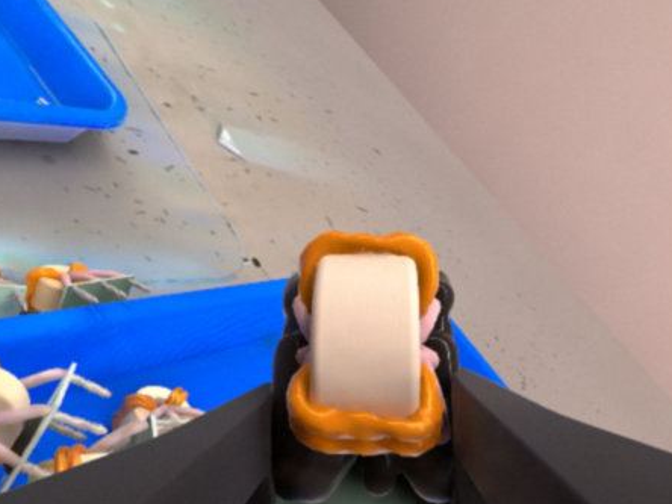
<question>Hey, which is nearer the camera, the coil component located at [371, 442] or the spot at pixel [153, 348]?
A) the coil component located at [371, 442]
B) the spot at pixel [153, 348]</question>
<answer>A</answer>
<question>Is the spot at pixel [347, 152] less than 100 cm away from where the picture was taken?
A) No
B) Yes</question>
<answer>B</answer>
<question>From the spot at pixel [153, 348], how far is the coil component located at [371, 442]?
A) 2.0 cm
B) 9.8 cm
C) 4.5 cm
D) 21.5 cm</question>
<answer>D</answer>
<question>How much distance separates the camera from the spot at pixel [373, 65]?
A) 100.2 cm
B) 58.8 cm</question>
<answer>A</answer>
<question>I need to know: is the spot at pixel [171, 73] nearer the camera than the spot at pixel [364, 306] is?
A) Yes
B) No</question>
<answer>B</answer>
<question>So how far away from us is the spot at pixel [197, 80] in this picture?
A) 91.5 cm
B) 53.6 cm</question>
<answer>B</answer>
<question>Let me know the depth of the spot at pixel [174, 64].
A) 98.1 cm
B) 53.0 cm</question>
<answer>B</answer>
